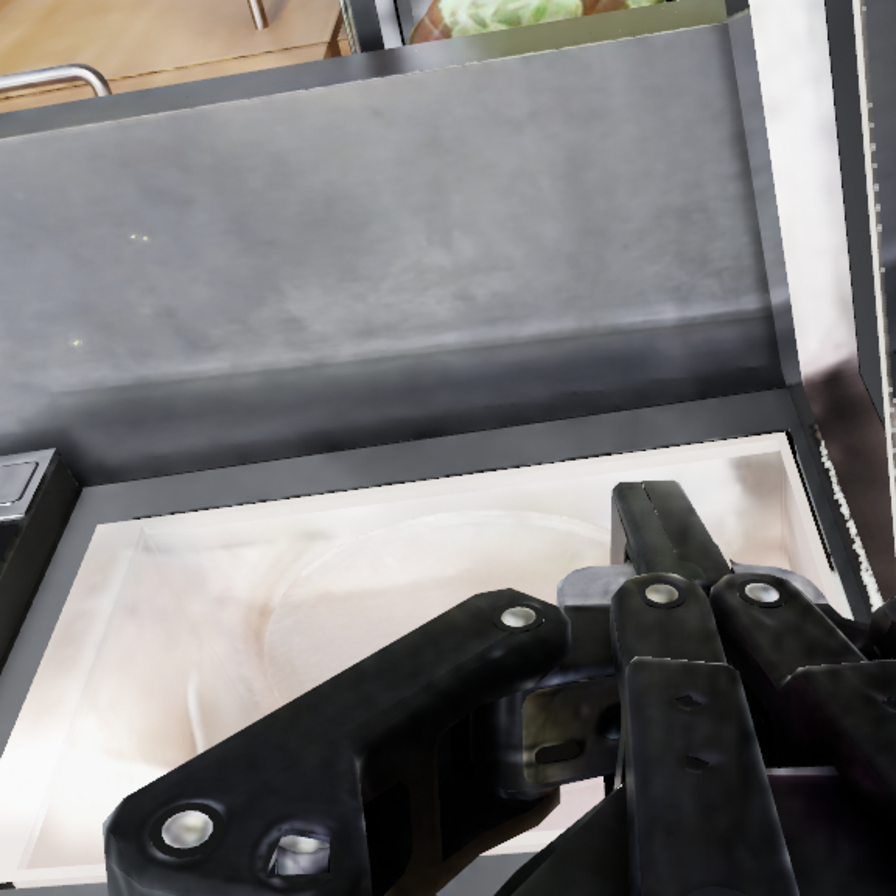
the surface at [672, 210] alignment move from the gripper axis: Right by 8.1cm, up by 0.4cm.
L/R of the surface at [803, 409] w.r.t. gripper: Right.
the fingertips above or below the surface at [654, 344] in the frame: Below.
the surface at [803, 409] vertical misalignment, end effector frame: Down by 8.2cm.
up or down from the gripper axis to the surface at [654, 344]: Down.
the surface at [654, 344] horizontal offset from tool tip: Right by 8.2cm.
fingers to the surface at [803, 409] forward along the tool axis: 31.3cm.
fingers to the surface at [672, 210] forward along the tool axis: 37.4cm.
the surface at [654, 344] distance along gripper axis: 40.3cm.
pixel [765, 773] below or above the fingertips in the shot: Below.
